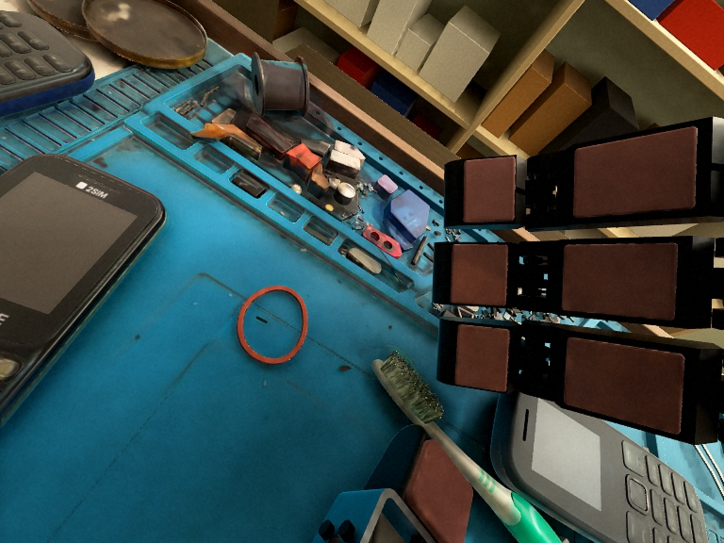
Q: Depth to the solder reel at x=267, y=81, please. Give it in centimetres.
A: The camera is separated from the solder reel at x=267, y=81 by 15.6 cm.
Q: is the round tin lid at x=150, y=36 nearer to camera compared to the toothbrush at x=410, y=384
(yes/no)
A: no
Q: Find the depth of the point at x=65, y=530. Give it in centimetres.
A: Along the camera's viewing axis, the point at x=65, y=530 is 8.0 cm out.
